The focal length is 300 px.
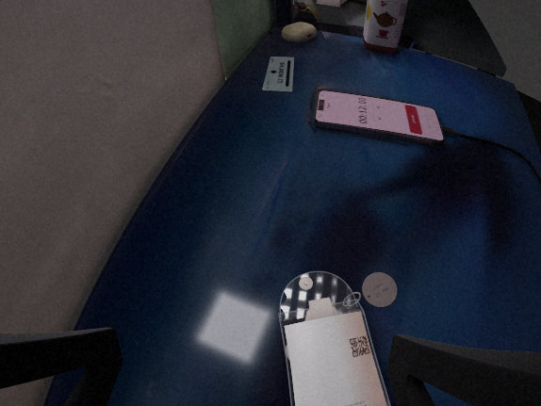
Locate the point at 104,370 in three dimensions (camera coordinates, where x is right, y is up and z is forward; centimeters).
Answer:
(-5.2, -5.2, 7.3)

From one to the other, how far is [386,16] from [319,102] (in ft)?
0.70

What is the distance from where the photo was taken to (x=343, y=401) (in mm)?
165

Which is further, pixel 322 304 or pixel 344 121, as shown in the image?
pixel 344 121

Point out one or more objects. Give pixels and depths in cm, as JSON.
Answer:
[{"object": "tea drink bottle", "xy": [379, 19], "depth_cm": 39.0}, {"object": "smartphone", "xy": [380, 110], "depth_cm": 33.5}, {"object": "cream rounded block", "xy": [301, 31], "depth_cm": 44.1}]

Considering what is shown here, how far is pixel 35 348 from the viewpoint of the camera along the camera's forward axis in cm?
4.8

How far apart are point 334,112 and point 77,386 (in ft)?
1.11

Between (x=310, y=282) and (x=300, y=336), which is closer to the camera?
(x=300, y=336)

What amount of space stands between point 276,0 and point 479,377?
2.032ft

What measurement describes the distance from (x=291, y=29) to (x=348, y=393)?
502mm

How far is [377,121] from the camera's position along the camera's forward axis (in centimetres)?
32.4

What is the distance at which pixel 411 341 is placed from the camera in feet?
0.23

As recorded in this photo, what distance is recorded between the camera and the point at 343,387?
170mm

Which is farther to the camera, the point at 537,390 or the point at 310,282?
the point at 310,282

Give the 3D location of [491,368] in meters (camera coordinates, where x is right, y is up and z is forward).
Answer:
(0.039, -0.029, 0.037)

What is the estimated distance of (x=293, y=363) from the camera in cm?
18.6

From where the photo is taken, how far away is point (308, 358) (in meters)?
0.18

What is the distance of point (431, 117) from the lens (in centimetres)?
32.9
